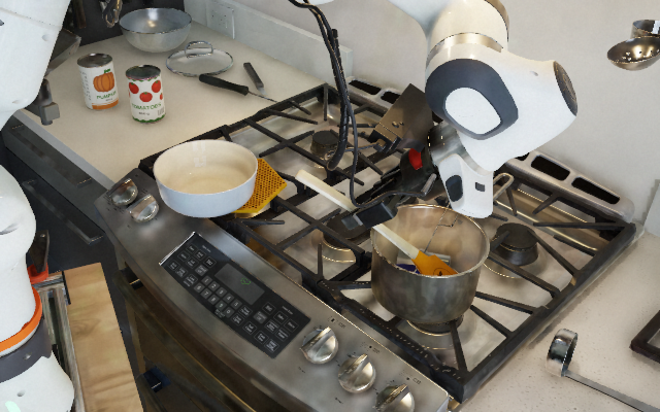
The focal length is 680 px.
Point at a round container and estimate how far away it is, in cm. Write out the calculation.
Location: (222, 189)
Opposite edges: (155, 178), (255, 178)
Apparent size = 255 - 155 = 100 px
True size ~ 18.2 cm
Distance = focal length * true size / apparent size = 680 * 18.2 / 100 = 123.8 cm
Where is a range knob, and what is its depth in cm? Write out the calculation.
Location: (320, 346)
Opposite edges: (306, 357), (334, 335)
Apparent size = sqrt((334 - 306)**2 + (357 - 335)**2) = 36 px
True size ~ 5.3 cm
Distance = focal length * true size / apparent size = 680 * 5.3 / 36 = 100.1 cm
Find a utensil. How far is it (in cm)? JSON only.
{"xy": [419, 260], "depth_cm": 99.0}
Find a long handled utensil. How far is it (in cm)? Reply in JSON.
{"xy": [559, 355], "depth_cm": 93.1}
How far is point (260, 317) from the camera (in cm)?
103.9
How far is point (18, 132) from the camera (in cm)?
162.0
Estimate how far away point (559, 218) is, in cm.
129.3
